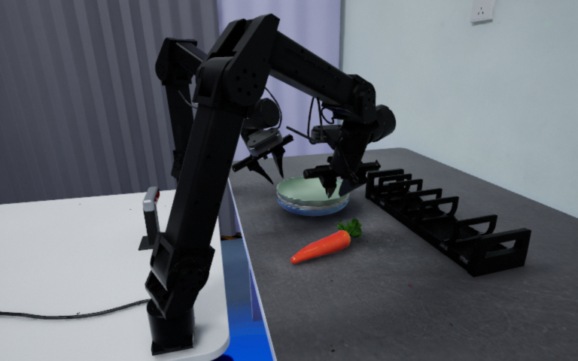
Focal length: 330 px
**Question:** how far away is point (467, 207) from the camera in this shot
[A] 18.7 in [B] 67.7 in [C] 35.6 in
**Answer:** [C] 35.6 in

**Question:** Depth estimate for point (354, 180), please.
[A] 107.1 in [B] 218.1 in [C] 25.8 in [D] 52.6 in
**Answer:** [C] 25.8 in

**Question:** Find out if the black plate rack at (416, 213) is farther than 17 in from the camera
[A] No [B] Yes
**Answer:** [B] Yes

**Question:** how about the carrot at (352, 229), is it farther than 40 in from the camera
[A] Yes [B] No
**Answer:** [B] No

